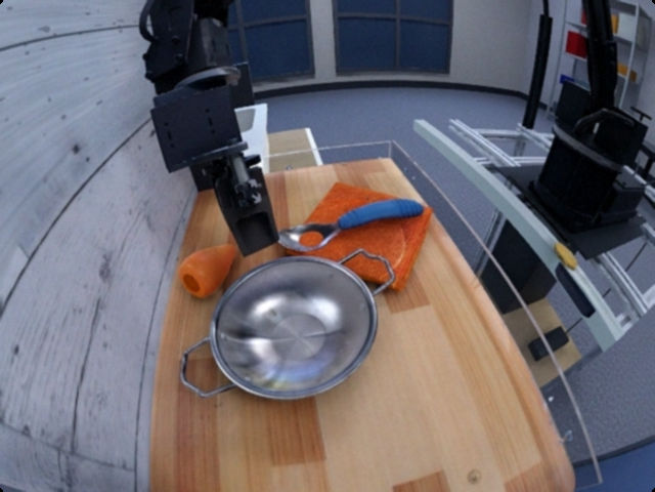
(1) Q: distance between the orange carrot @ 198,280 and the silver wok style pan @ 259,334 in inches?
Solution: 2.3 inches
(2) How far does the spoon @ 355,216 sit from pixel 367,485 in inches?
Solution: 7.5 inches
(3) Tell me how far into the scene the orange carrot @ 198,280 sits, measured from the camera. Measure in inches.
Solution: 7.2 inches
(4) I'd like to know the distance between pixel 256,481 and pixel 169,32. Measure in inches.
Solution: 9.7 inches
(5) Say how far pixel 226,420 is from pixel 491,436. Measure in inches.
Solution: 6.1 inches
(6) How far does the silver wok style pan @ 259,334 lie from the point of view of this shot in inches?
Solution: 6.9 inches
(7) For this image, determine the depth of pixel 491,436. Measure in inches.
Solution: 4.5 inches
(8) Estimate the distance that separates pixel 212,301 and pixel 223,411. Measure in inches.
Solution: 3.4 inches
